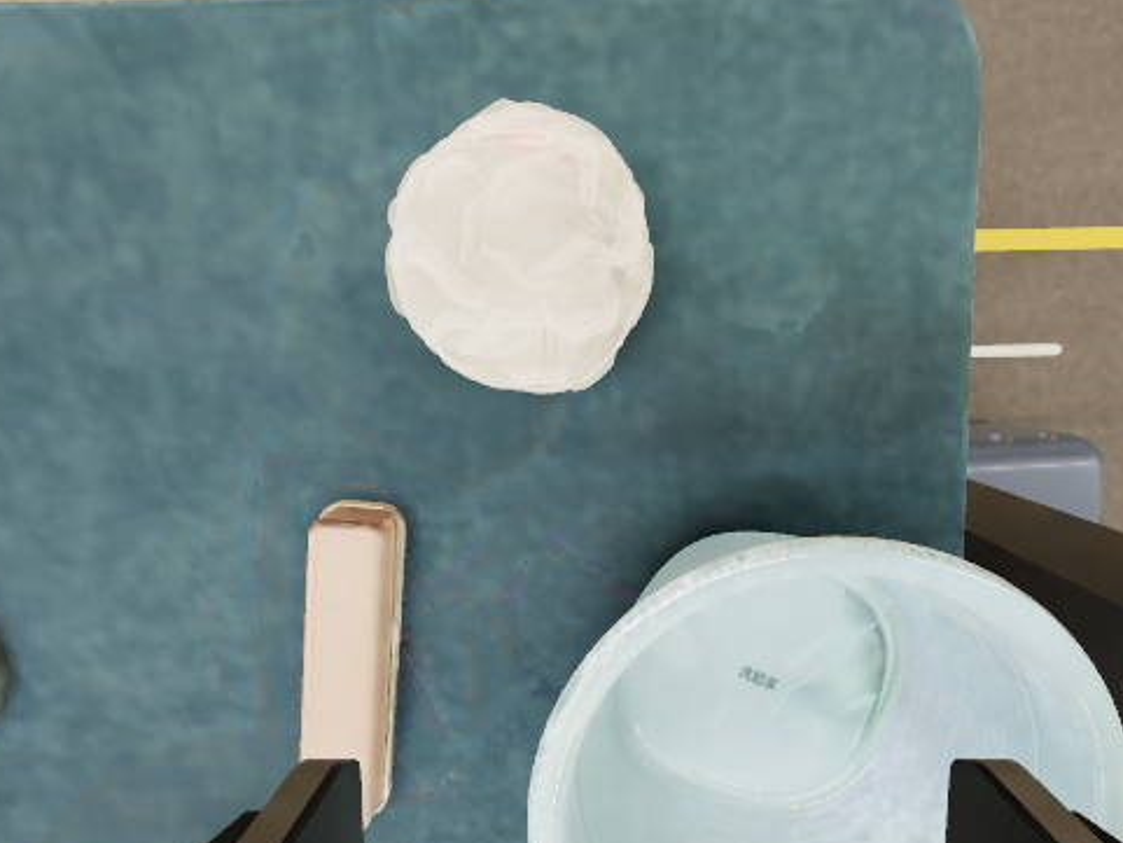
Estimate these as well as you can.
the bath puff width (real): 4.7 in
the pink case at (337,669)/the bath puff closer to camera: the bath puff
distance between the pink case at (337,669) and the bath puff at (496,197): 10.7 in
